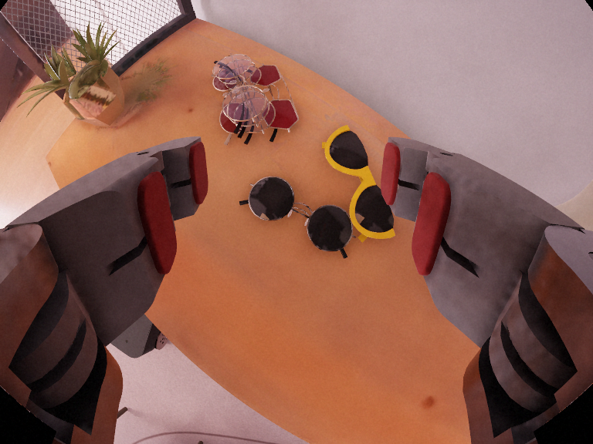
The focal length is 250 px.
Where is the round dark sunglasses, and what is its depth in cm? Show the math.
Location: (320, 227)
Opposite edges: (251, 187), (350, 238)
Size in pixels = sqrt((350 - 251)^2 + (238 - 187)^2) = 111 px
True size: about 12.0 cm
Distance = focal length * true size / size in pixels = 250 * 12.0 / 111 = 27.0 cm
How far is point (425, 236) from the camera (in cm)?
7.0
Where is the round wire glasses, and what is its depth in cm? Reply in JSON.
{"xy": [249, 100], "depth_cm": 25.2}
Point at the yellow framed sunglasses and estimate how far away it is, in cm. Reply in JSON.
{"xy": [365, 216], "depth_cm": 26.1}
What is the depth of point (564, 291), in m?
0.019
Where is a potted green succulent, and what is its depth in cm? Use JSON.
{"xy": [104, 99], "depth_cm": 24.8}
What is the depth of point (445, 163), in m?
0.068
